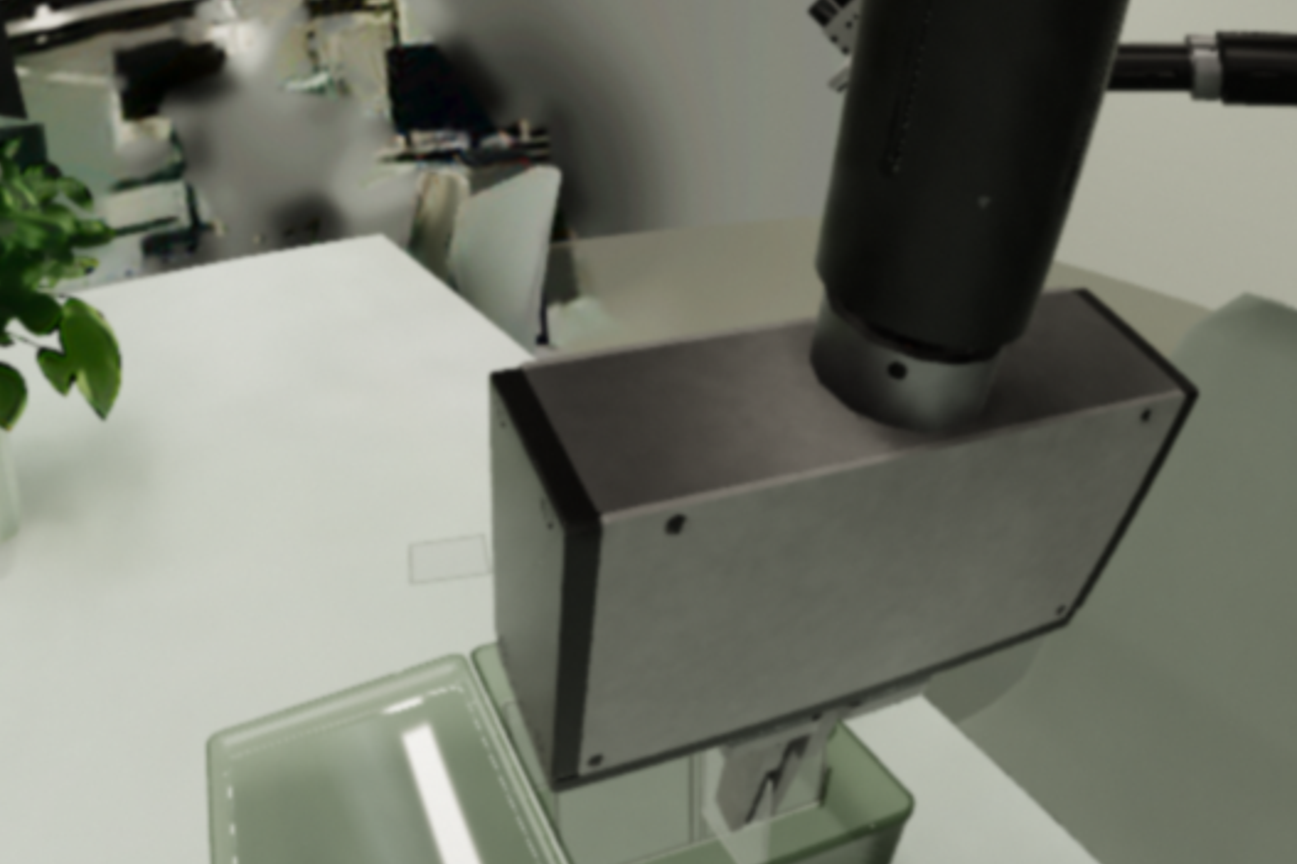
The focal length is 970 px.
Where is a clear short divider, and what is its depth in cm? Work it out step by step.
Position in the image: (471, 562)
Opposite edges: (408, 564), (486, 554)
Size in the image = √((486 − 408)² + (564 − 554)²) = 79 px
Physical size ≈ 4.7 cm
Distance = focal length × physical size / size in the image = 970 × 4.7 / 79 = 57.7 cm
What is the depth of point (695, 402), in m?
0.169
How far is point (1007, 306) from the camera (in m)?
0.142
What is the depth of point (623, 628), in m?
0.169
